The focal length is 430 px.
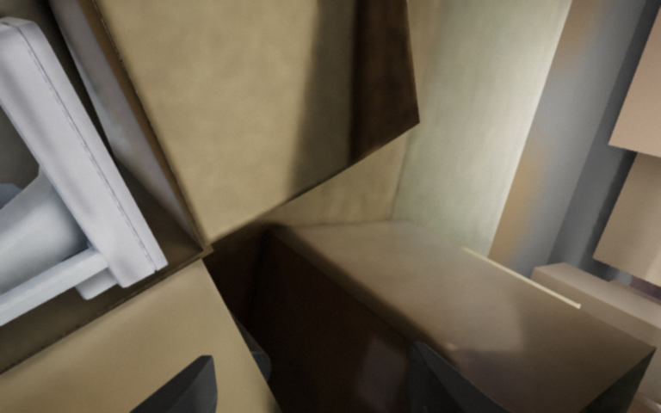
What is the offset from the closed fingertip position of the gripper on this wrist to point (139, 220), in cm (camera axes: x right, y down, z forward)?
(-10.1, -3.3, 13.0)

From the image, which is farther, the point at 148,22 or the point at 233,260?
the point at 233,260

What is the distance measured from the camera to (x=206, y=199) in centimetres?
26.5

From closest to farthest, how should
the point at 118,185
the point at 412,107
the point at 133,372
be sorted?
1. the point at 118,185
2. the point at 133,372
3. the point at 412,107

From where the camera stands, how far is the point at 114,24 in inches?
7.94

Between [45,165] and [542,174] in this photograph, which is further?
[542,174]

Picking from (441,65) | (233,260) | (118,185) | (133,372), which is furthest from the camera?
(441,65)

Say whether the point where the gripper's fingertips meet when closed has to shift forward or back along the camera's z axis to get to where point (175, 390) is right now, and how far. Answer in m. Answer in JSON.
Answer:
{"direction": "back", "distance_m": 0.024}

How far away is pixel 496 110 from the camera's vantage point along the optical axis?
1255 mm

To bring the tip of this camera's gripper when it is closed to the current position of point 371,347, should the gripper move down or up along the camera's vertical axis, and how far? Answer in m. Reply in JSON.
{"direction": "down", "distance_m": 0.175}

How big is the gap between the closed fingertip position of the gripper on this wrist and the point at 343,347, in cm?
63.3

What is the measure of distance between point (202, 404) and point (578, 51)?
5.526 ft

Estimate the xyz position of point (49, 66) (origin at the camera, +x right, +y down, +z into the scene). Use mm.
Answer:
(-124, -62, 190)

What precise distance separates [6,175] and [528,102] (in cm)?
138.8

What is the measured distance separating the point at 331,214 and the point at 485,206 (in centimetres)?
66.1

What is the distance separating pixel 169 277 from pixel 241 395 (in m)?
0.117

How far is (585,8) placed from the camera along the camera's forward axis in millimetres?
1365

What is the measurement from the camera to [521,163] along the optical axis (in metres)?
1.469

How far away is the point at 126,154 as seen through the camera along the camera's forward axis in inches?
13.94

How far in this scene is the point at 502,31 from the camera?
114.0 cm

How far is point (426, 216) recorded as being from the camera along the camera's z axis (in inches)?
48.43

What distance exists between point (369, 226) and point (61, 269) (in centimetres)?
85.9

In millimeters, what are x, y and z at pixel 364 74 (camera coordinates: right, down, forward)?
(24, -93, 303)

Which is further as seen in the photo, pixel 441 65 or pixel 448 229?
pixel 448 229

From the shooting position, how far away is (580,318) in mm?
799

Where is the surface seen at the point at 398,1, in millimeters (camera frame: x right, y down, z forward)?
(49, -146, 307)

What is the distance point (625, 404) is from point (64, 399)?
86.2 cm
